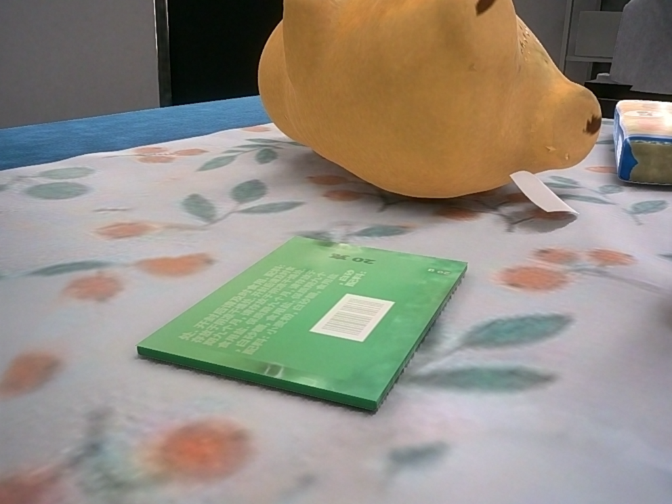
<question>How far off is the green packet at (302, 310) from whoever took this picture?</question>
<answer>That's 19.2cm.</answer>
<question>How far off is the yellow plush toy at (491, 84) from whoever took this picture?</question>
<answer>That's 25.9cm.</answer>
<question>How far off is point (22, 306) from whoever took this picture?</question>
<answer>That's 20.2cm.</answer>
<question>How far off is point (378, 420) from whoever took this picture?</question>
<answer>That's 14.8cm.</answer>
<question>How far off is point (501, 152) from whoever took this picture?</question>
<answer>That's 28.0cm.</answer>
